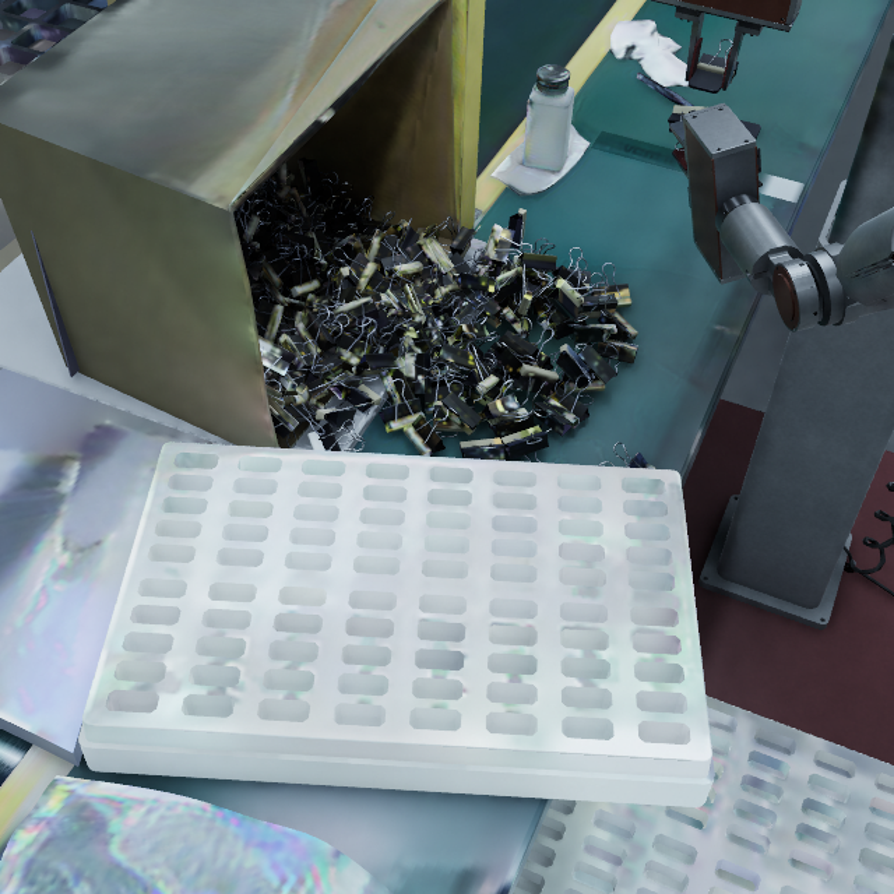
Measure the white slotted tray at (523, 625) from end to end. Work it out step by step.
Real size ≈ 48.1 cm
Endpoints: (116, 604), (699, 639)
Size in the image = sqrt((699 - 116)^2 + (639 - 604)^2) = 584 px
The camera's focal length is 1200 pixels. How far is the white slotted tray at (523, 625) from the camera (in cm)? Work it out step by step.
Distance = focal length * real size / size in the image = 1200 * 48.1 / 584 = 98.8 cm
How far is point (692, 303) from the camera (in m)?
1.381
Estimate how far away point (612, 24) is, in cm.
183.8
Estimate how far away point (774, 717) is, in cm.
151.0
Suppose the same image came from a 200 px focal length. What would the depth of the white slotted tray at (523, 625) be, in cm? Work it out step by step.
Distance = focal length * real size / size in the image = 200 * 48.1 / 584 = 16.5 cm
